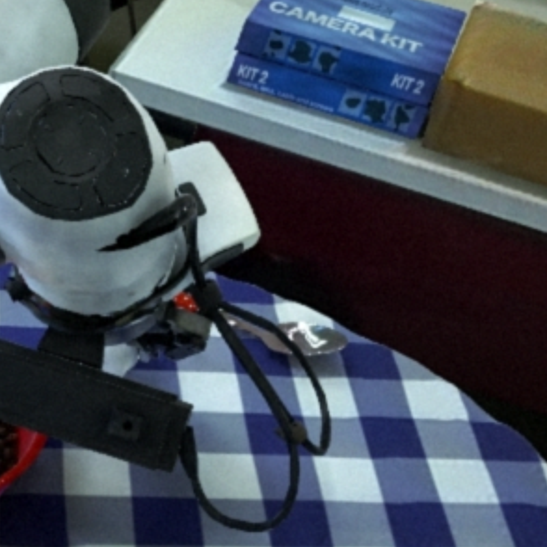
Q: I need to know which of the surface at (501, 369) and the surface at (34, 250) is farther from the camera.
A: I think the surface at (501, 369).
Q: Which is the closer of the two, the surface at (10, 140) or the blue carton at (350, 47)?
A: The surface at (10, 140) is closest.
Q: How much greater is the camera distance to the long brown carton at (503, 116) than to the surface at (177, 183) (feet)?
A: 1.7 ft behind.
Q: Who is nearer to the camera, the surface at (26, 121) or the surface at (170, 80)?
A: It looks like the surface at (26, 121) is nearer.
Q: How distant is the long brown carton at (503, 116) from the blue carton at (350, 47) (feet)?
A: I'd say 0.5 ft.
Q: Range to the surface at (523, 289) (feet)?
A: About 4.2 ft.
Q: How far apart, point to point, are the surface at (177, 183) and the surface at (10, 140) (feet)?
A: About 0.6 ft, straight-line.
